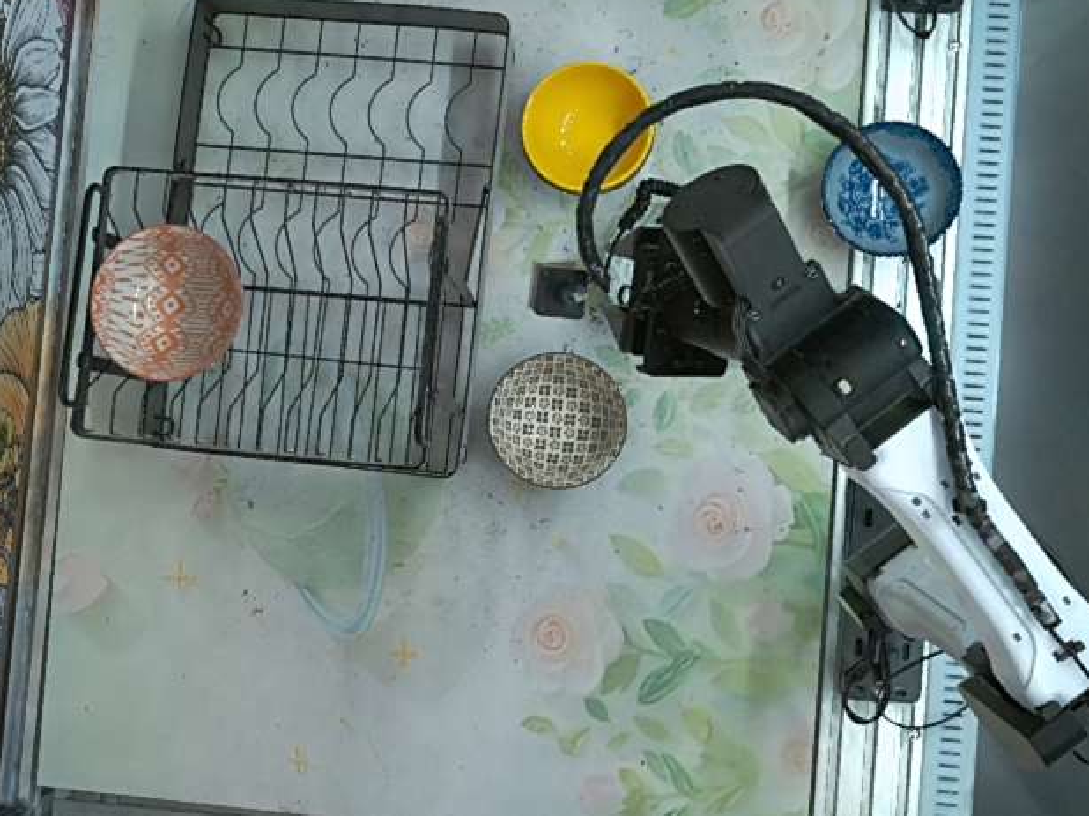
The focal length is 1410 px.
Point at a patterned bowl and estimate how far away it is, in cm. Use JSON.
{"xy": [161, 279], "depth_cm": 108.6}
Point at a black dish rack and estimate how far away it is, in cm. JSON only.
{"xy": [471, 22], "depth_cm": 124.1}
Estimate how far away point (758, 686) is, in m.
1.232
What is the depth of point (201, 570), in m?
1.285
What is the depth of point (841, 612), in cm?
122.6
